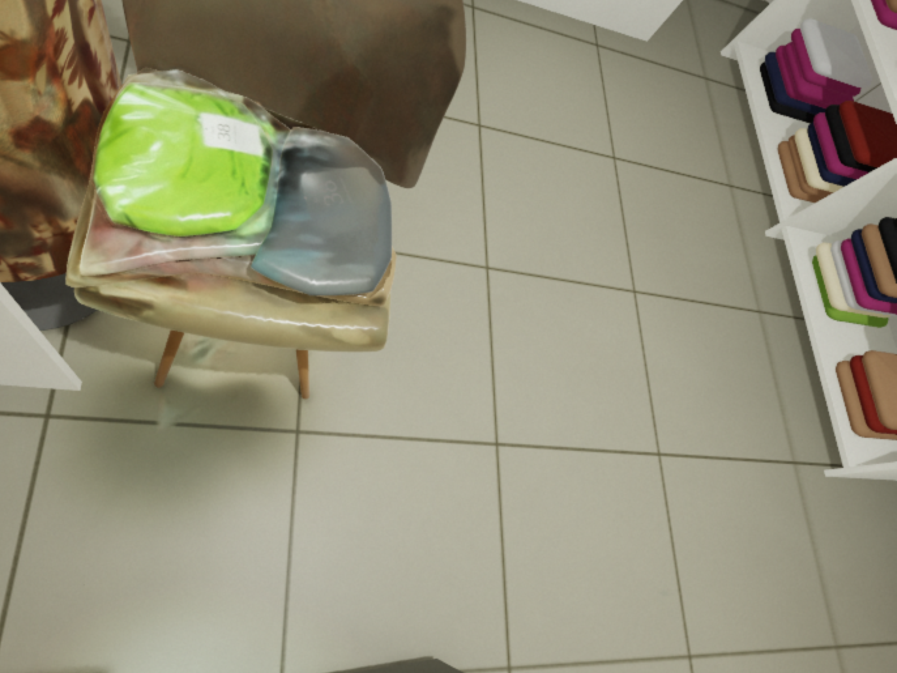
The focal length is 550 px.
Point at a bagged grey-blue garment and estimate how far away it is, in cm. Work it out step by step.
Location: (349, 190)
Opposite edges: (275, 201), (391, 233)
Apparent size = √((391 - 275)² + (233 - 201)²) = 120 px
Physical size ≈ 14.8 cm
Distance from the camera = focal length × physical size / apparent size = 550 × 14.8 / 120 = 67.8 cm
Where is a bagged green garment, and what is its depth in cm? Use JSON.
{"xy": [179, 171], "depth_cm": 61.4}
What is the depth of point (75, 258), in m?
0.610
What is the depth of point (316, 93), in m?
0.794
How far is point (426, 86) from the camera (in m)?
0.867
